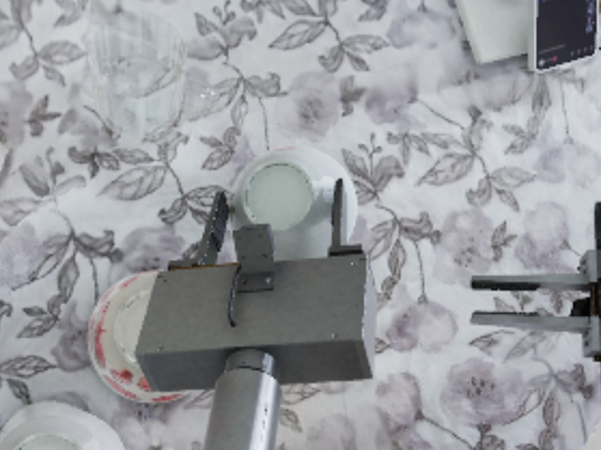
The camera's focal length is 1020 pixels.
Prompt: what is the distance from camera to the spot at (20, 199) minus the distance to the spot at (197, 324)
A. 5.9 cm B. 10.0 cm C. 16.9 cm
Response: C.

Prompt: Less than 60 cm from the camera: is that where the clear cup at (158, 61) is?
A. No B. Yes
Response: A.

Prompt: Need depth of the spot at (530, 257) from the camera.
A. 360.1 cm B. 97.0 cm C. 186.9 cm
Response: B.

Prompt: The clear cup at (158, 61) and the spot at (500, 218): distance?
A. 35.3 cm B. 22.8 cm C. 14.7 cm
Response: A.

